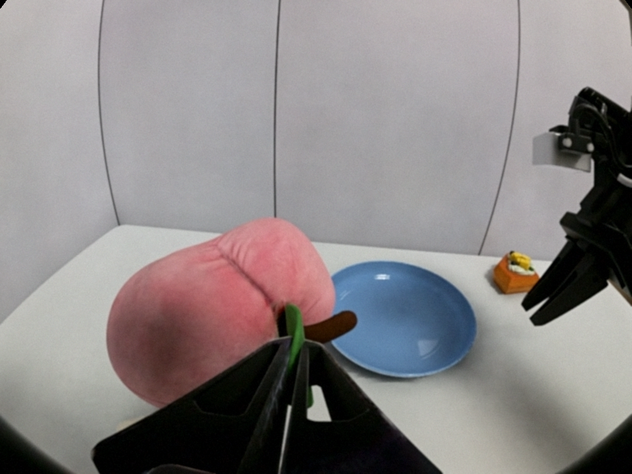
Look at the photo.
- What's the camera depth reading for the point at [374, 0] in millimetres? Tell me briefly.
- Somewhere near 289 millimeters.
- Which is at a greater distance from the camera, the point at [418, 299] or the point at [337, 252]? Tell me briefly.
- The point at [337, 252] is more distant.
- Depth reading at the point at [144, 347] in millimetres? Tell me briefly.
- Approximately 76 millimeters.
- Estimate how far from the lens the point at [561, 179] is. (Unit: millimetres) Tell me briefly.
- Around 371 millimeters.
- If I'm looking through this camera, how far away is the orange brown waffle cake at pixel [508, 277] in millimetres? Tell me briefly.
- Depth: 344 millimeters.
